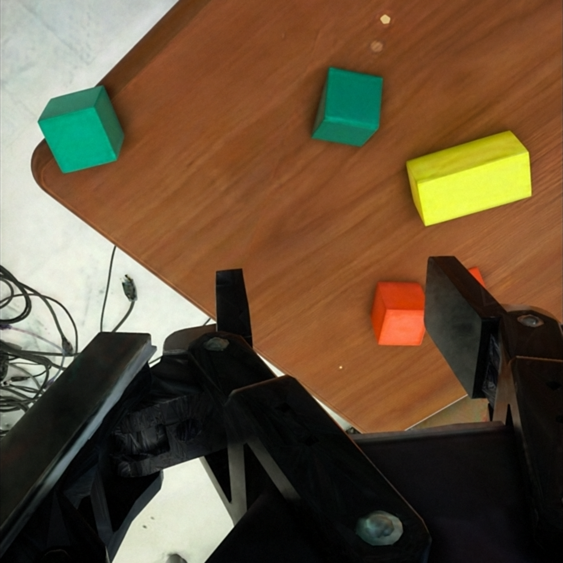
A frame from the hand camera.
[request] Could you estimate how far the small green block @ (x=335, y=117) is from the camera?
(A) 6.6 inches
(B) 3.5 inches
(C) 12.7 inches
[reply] C
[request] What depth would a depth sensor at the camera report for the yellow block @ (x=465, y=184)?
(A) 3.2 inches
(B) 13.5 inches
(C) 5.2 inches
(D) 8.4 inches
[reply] B
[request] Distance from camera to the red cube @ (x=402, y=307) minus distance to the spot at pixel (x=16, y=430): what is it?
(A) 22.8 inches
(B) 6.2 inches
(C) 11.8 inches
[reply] C
